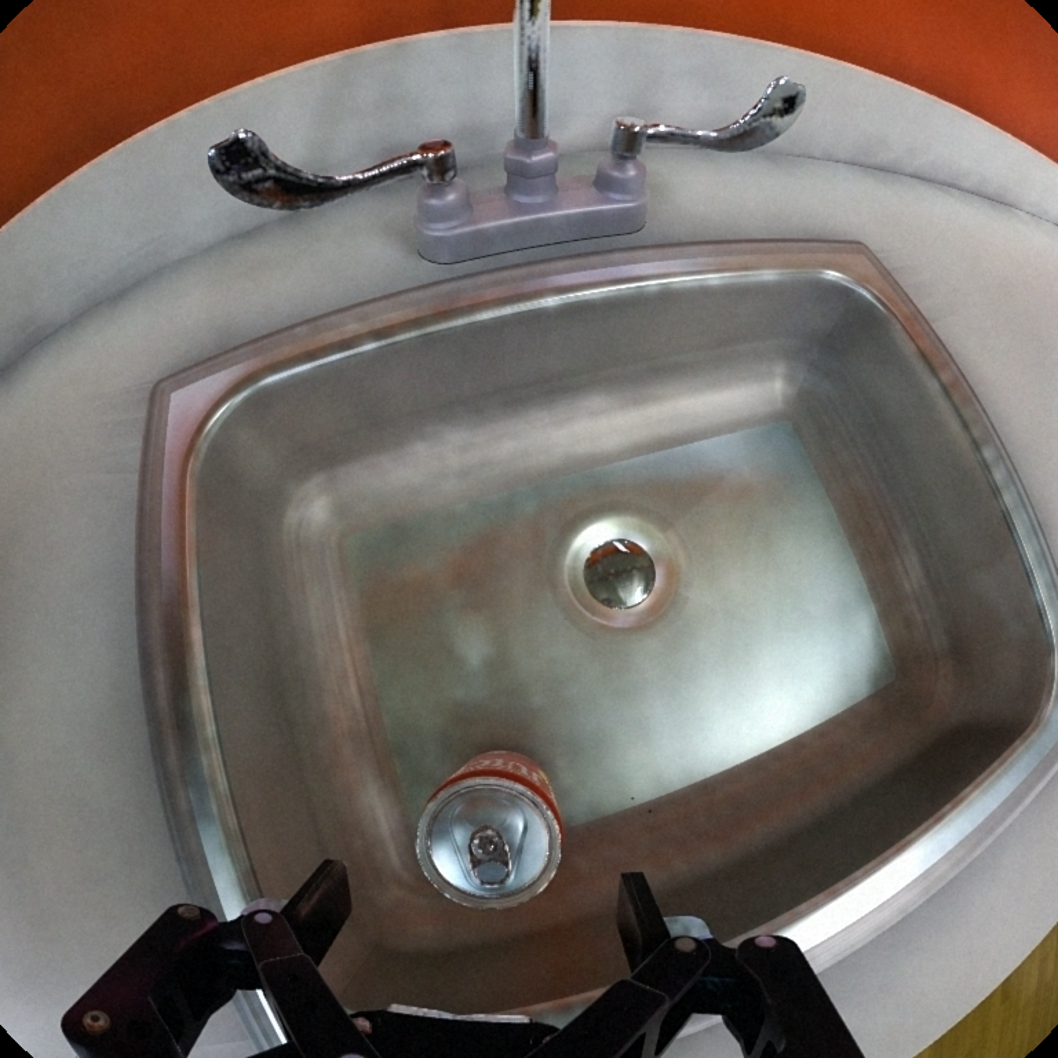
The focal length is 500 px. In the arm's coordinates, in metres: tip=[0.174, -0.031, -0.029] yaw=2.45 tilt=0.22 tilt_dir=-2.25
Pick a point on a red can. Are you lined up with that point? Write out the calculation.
Red can: pixel (488, 852)
Where the gripper would land: (489, 863)
Error right in the picture ≈ 0.000 m
Error up in the picture ≈ 0.005 m
Picture right, in the arm's axes = (cos(yaw), sin(yaw)) = (cos(2.45), sin(2.45)) = (-0.770, 0.638)
Picture up, in the arm's axes = (-sin(yaw), cos(yaw)) = (-0.638, -0.770)
Move = error right * picture right + error up * picture up = 0.000 * (-0.770, 0.638) + 0.005 * (-0.638, -0.770) = (-0.003, -0.004) m
Goal = tip + move = (0.174, -0.031) + (-0.003, -0.004) = (0.171, -0.035) m
Distance to move = sqrt((-0.003)^2 + (-0.004)^2) = 0.005 m
Lined up (within 0.02 m)? 0.005 < 0.02, so yes
